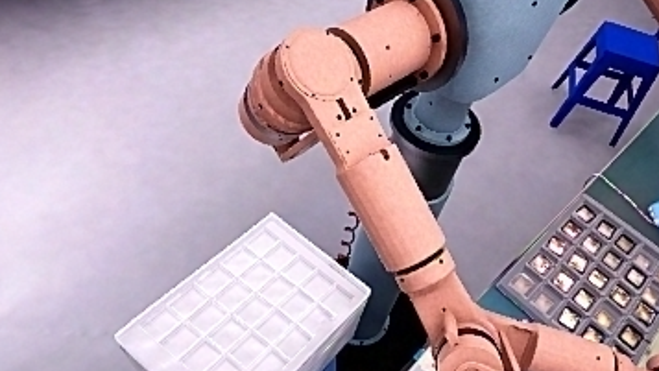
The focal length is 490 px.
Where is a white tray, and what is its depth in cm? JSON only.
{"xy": [235, 336], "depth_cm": 92.3}
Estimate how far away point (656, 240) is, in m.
1.182
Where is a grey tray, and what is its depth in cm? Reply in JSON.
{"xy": [645, 257], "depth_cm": 113.0}
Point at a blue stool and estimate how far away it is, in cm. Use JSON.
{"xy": [615, 50], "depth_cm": 224.2}
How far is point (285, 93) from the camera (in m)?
0.515
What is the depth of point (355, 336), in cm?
162.9
